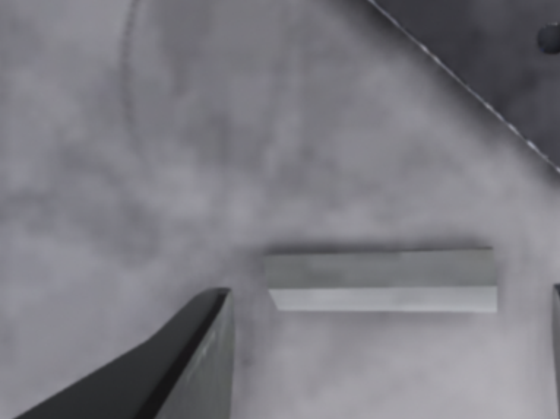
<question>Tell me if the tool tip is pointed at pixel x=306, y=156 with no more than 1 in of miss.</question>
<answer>no</answer>
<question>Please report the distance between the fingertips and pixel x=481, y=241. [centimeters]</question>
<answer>2.6 cm</answer>
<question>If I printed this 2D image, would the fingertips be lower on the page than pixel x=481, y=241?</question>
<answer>yes</answer>
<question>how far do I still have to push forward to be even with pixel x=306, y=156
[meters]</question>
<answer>0.005 m</answer>
